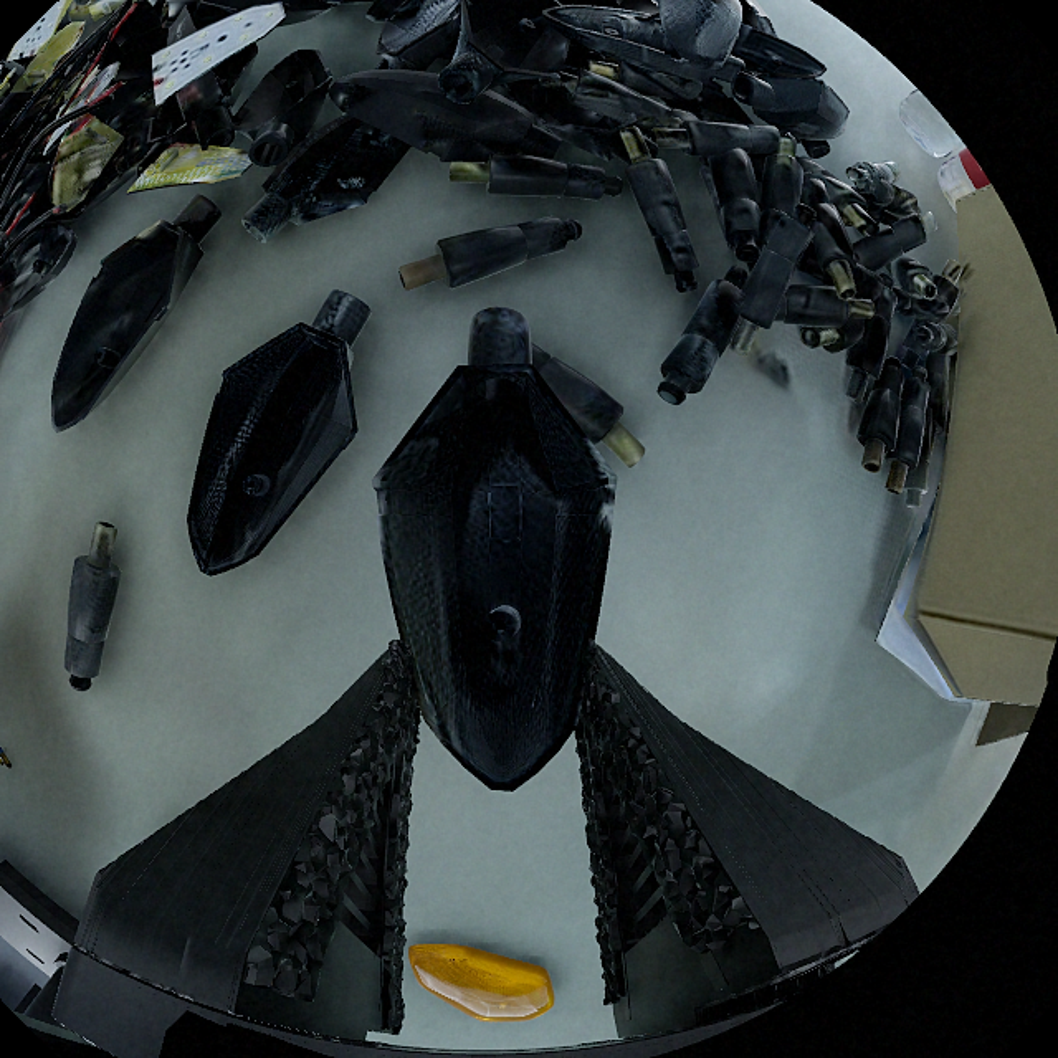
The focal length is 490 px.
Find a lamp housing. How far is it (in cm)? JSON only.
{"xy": [485, 561], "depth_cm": 11.1}
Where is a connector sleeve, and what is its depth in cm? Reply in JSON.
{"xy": [91, 572], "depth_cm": 12.1}
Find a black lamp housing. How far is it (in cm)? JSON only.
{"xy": [354, 146], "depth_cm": 13.6}
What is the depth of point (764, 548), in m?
0.18
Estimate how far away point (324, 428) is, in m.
0.15
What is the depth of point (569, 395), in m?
0.15
